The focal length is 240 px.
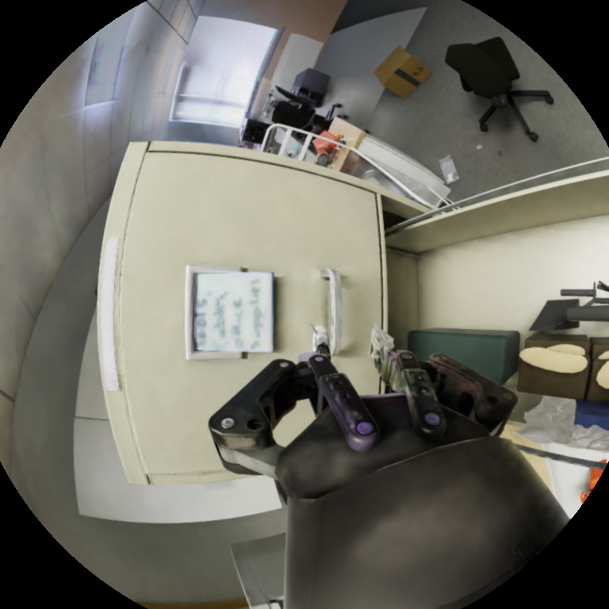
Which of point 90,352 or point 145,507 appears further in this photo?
point 90,352

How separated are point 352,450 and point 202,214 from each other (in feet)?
0.751

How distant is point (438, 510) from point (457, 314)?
562 millimetres

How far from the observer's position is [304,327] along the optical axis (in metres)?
0.252

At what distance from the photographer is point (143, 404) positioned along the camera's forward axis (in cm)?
17.6

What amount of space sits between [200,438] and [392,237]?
49.2 cm

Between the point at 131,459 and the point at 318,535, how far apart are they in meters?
0.254

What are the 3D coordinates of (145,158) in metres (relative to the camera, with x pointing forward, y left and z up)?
(0.177, 0.169, 0.156)

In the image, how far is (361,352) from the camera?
286 mm

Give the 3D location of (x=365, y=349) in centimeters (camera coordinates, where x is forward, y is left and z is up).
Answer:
(28.8, -7.7, -5.7)

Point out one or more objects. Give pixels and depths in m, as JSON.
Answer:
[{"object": "chair", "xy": [482, 128], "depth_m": 0.975}, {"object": "paper note", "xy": [235, 296], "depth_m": 0.216}, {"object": "small black tripod", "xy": [570, 314], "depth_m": 0.145}]

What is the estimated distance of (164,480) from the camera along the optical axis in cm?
17.4

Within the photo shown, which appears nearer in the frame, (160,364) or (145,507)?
(160,364)

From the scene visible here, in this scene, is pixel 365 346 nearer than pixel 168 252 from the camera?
No

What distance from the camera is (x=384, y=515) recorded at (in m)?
0.027

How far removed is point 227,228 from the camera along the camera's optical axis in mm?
218

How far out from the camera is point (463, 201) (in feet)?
0.803

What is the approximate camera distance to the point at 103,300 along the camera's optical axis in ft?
0.534
